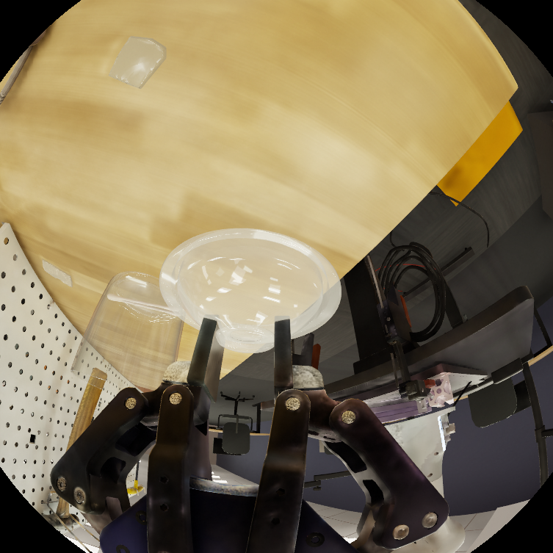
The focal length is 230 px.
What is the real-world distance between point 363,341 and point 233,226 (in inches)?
15.75

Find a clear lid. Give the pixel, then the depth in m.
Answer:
[247,280], 0.090 m

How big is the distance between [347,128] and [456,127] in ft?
0.221

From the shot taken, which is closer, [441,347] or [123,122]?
[123,122]

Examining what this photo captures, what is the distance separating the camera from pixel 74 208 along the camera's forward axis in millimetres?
124

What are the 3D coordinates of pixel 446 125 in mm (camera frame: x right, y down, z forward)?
(93, -83, 84)

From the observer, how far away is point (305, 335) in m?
0.546

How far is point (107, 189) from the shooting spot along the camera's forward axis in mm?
117

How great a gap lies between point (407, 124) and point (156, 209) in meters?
0.156

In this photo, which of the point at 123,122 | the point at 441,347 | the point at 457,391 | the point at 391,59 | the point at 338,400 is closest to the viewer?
the point at 391,59

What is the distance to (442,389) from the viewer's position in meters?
0.263

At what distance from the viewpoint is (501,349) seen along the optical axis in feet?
0.928

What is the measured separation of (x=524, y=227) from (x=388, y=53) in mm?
1875

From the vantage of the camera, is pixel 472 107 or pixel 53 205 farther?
pixel 53 205

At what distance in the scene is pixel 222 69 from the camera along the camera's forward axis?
0.073 m

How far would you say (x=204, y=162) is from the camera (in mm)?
111

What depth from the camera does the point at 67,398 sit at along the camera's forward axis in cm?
24.3

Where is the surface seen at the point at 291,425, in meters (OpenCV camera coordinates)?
(0.005, 0.046, 0.062)
